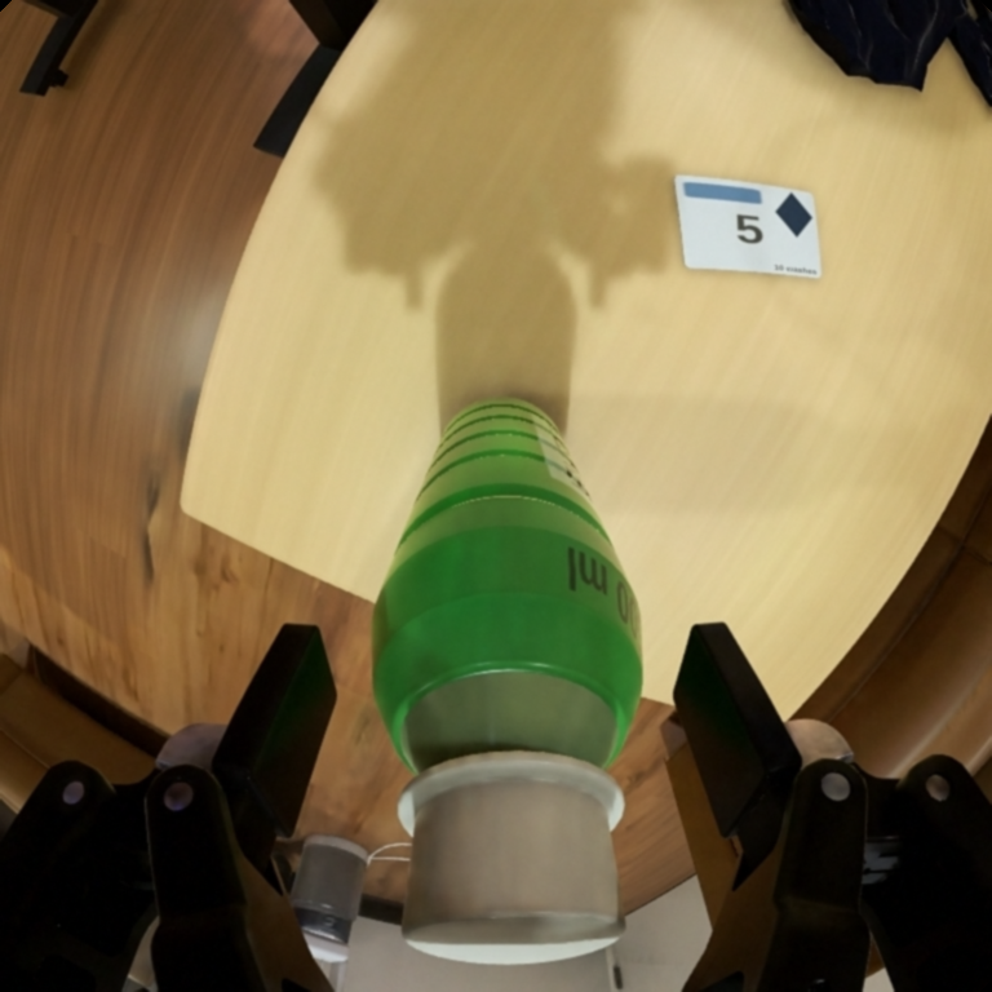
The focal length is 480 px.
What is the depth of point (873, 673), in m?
0.492
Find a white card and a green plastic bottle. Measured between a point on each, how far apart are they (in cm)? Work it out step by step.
White card: pixel (726, 237), depth: about 19.5 cm
Green plastic bottle: pixel (506, 579), depth: about 8.1 cm
Offset across the image: about 18.3 cm
Depth offset = 19.5 - 8.1 = 11.4 cm
Total distance = sqrt(offset across the image^2 + depth offset^2) = sqrt(18.3^2 + 11.4^2) = 21.6 cm
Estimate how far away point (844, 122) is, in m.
0.162
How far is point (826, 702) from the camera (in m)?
0.562
